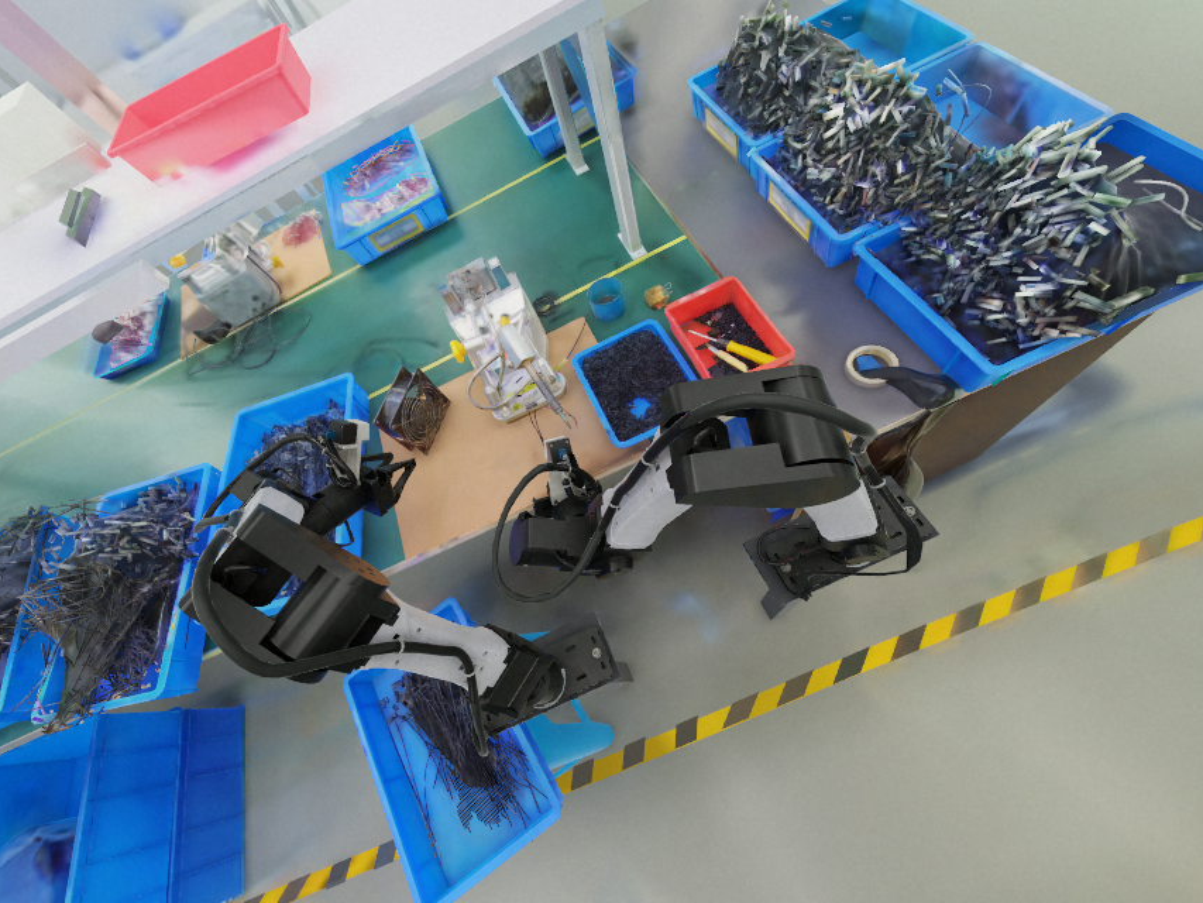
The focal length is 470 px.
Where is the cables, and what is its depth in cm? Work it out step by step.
Position in the image: (117, 594)
Edges: (27, 585), (174, 620)
Size in the image = √((174 - 27)² + (620 - 585)²) = 151 px
Real size ≈ 27.2 cm
Depth = focal length × real size / size in the image = 470 × 27.2 / 151 = 84.7 cm
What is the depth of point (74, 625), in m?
0.835
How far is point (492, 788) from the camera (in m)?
0.873
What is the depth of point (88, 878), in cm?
107.5
